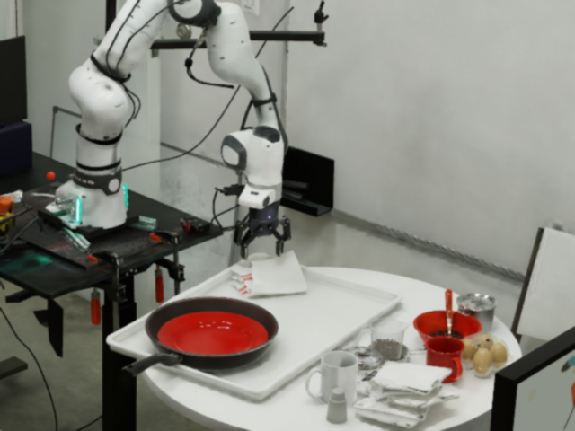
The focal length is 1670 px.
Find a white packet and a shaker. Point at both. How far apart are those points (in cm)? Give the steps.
White packet: pixel (392, 380), depth ≈ 364.4 cm
Shaker: pixel (340, 417), depth ≈ 361.1 cm
Difference in the image plane ≈ 13.6 cm
Depth difference = 364.4 − 361.1 = 3.3 cm
Distance = √(difference in the image plane² + depth difference²) = √(13.6² + 3.3²) = 14.0 cm
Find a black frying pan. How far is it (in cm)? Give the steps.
Pixel: (179, 356)
Edge pixels: (149, 337), (278, 329)
Size in the image = √((278 − 149)² + (337 − 329)²) = 129 px
Actual size ≈ 30.7 cm
Depth = focal length × actual size ÷ size in the image = 1670 × 30.7 ÷ 129 = 397.4 cm
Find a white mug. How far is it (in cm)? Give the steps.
Pixel: (335, 362)
Edge pixels: (306, 376), (357, 379)
Size in the image = √((357 − 306)² + (379 − 376)²) = 51 px
Actual size ≈ 11.3 cm
Depth = focal length × actual size ÷ size in the image = 1670 × 11.3 ÷ 51 = 370.0 cm
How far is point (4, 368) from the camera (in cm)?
520.2
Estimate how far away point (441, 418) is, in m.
3.654
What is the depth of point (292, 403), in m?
3.695
